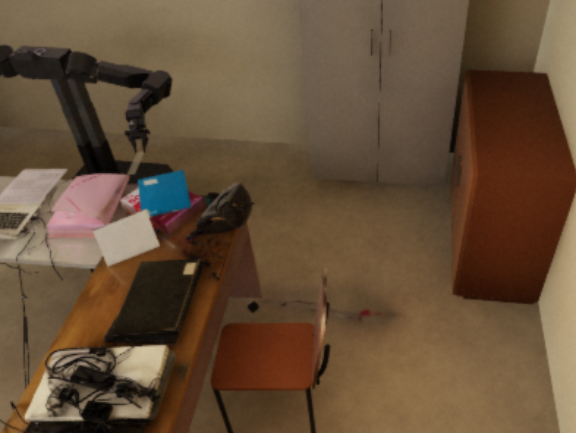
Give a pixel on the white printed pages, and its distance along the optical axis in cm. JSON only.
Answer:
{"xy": [34, 184], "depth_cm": 270.8}

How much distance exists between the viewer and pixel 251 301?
2.998 m

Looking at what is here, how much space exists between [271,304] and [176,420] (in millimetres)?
1254

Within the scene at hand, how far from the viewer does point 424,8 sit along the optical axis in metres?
2.796

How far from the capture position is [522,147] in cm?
242.2

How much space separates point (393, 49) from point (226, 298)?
1.677 m

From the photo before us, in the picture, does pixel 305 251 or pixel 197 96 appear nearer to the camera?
pixel 305 251

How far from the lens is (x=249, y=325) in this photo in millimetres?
2321

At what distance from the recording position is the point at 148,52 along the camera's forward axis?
3.880 m

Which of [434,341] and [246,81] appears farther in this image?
[246,81]

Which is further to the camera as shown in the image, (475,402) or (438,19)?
(438,19)

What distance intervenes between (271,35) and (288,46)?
0.120 meters

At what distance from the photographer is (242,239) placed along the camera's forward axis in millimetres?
2477

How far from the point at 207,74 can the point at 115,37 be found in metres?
0.647

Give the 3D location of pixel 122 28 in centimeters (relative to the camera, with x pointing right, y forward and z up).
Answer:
(-109.3, 380.6, 125.1)

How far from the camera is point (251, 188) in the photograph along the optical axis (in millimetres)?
3752

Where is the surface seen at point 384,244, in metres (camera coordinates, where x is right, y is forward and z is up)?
(0.586, 3.229, -0.169)

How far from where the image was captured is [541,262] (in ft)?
8.348
